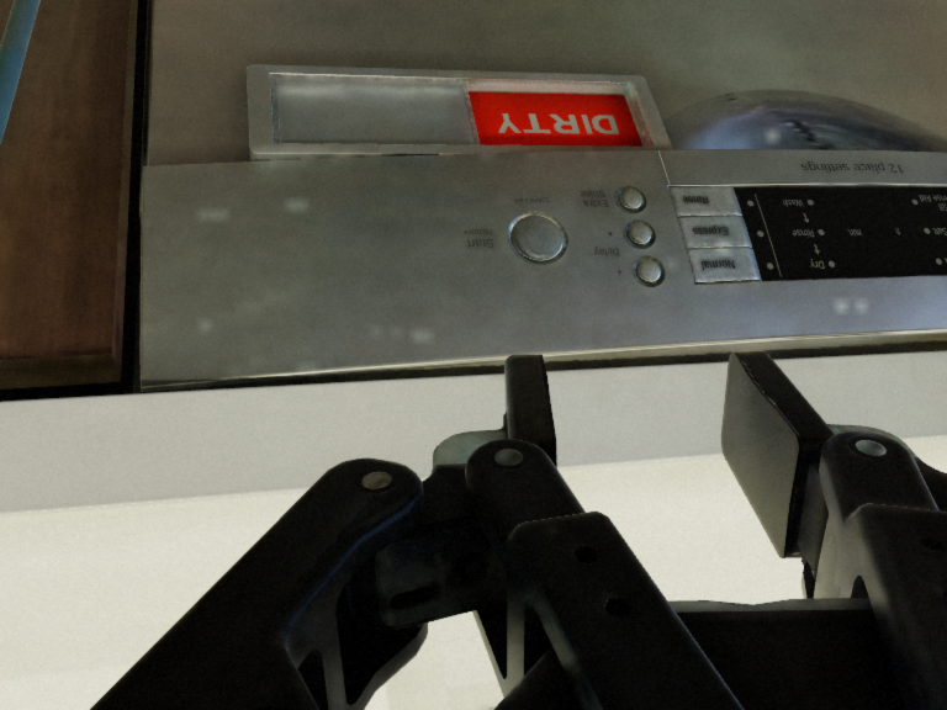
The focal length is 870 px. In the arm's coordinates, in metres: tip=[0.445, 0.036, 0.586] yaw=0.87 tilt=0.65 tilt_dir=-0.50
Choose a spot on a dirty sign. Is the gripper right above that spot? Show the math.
Dirty sign: at (371, 112)
Spot straight below the gripper: above the image
Gap right in the image ≈ -0.040 m
Gap up in the image ≈ -0.100 m
Image right, in the arm's axes = (cos(yaw), sin(yaw)) = (cos(0.87), sin(0.87)) = (0.645, 0.764)
Image up, in the arm's axes = (-sin(yaw), cos(yaw)) = (-0.764, 0.645)
Move = gap right * image right + gap up * image up = -0.040 * (0.645, 0.764) + (-0.100) * (-0.764, 0.645) = (0.051, -0.095) m
Target = tip + move = (0.445, 0.036) + (0.051, -0.095) = (0.496, -0.059) m
Distance to move = sqrt(0.051^2 + (-0.095)^2) = 0.108 m
Lined up (within 0.02 m)? 0.108 >= 0.02, so no
